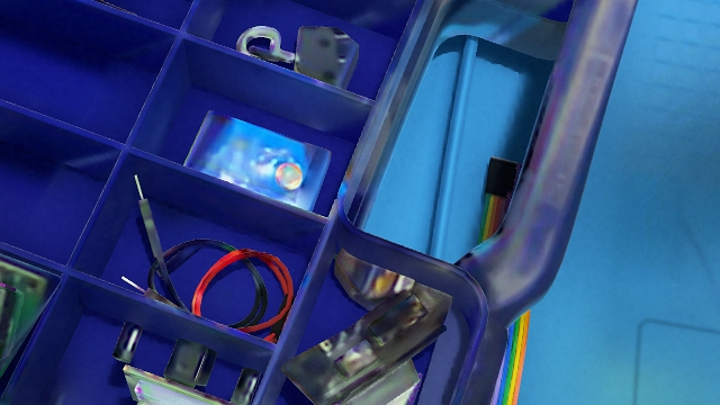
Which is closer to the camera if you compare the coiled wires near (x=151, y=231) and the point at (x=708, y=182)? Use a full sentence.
Of the point at (x=708, y=182) and the coiled wires near (x=151, y=231), the one nearer the lens is the coiled wires near (x=151, y=231).
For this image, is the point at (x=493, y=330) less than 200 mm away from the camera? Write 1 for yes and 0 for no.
0
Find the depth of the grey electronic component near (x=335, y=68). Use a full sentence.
The grey electronic component near (x=335, y=68) lies at roughly 332 mm from the camera.
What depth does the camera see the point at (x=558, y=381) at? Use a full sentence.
The depth of the point at (x=558, y=381) is 359 mm.
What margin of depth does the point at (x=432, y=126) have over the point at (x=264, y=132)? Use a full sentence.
The point at (x=432, y=126) is farther from the camera than the point at (x=264, y=132) by 60 mm.
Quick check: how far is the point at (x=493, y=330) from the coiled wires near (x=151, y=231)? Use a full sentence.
The segment joining the point at (x=493, y=330) and the coiled wires near (x=151, y=231) has a length of 85 mm.
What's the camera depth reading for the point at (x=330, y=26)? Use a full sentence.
The point at (x=330, y=26) appears at a camera distance of 345 mm.
